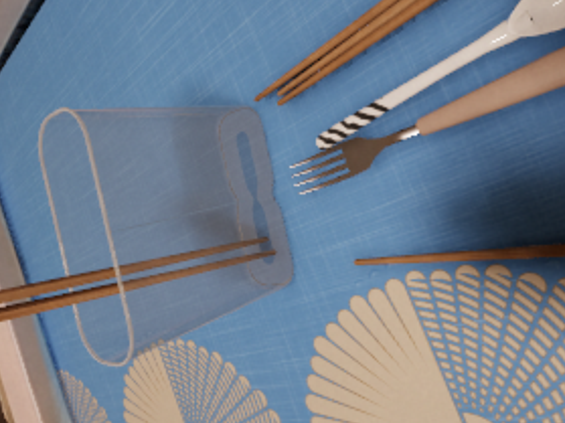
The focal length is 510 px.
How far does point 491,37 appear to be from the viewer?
25.4 centimetres

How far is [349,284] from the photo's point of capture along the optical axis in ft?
1.13

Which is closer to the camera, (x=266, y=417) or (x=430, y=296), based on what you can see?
(x=430, y=296)

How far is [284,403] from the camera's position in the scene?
0.40 m

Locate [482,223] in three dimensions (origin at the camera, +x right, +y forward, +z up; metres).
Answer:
(0.106, 0.286, -0.006)

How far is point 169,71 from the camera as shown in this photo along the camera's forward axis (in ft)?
1.37

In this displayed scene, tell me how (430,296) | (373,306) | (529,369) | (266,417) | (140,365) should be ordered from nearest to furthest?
(529,369)
(430,296)
(373,306)
(266,417)
(140,365)

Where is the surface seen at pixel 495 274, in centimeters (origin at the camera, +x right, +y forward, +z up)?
(11.2, 28.7, -3.3)

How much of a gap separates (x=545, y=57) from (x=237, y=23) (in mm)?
203

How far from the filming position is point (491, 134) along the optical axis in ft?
0.90

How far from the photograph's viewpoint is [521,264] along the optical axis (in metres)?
0.28

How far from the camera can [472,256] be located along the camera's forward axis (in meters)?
0.29

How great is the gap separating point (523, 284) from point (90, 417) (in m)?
0.55

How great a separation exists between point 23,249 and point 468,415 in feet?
1.93

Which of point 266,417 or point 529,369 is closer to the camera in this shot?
point 529,369

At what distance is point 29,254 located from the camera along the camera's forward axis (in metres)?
0.66

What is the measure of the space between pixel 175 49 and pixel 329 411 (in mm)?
306
